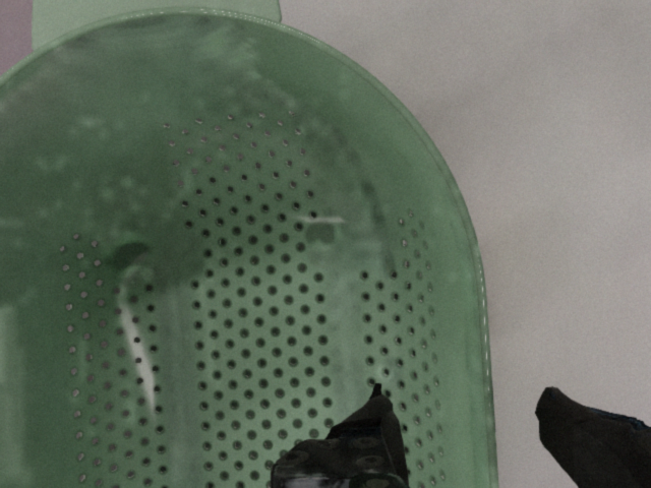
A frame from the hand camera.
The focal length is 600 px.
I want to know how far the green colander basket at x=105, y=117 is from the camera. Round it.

0.23m

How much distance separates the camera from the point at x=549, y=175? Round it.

0.25m

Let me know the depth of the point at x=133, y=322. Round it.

0.27m

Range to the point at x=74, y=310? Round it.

0.26m

